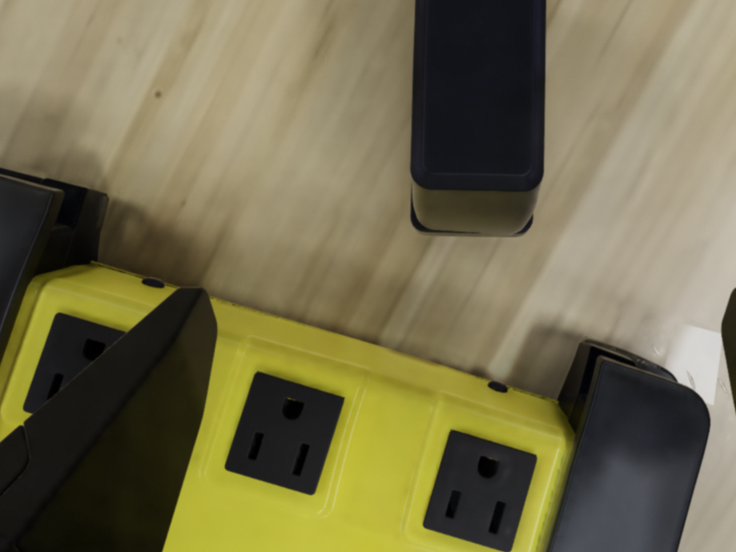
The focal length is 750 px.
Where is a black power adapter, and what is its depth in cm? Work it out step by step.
Location: (472, 39)
Endpoints: (411, 109), (544, 111)
Size in the image = √((544 − 411)² + (111 − 109)²) = 133 px
Physical size ≈ 3.0 cm
Distance from the camera = focal length × physical size / size in the image = 750 × 3.0 / 133 = 16.9 cm
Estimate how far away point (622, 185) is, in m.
0.243
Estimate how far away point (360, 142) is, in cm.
24.1
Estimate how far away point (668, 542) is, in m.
0.212
